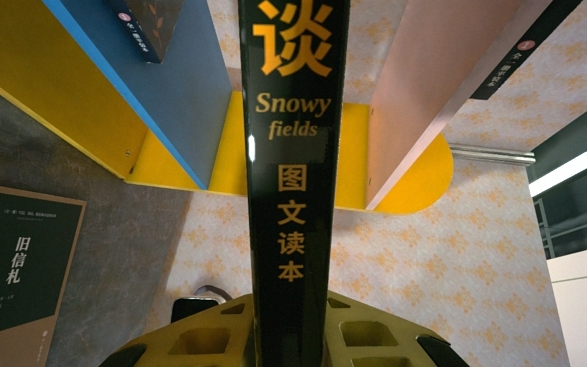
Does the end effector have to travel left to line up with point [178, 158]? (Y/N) Y
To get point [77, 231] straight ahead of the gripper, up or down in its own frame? In the gripper's frame, pointing straight at point [77, 231] requires the gripper to move down.
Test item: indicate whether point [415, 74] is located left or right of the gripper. Right!
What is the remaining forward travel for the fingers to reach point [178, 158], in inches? Roughly 11 in ahead of the tips.
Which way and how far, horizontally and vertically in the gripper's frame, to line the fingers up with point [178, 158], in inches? Shift 5 in left and 2 in down.
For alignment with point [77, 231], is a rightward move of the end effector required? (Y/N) N
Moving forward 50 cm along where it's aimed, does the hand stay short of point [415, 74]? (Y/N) N
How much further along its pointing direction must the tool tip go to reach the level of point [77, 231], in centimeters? Roughly 27 cm.
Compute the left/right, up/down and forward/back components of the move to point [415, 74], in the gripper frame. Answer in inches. Go 5 in right, 2 in up and 9 in forward.
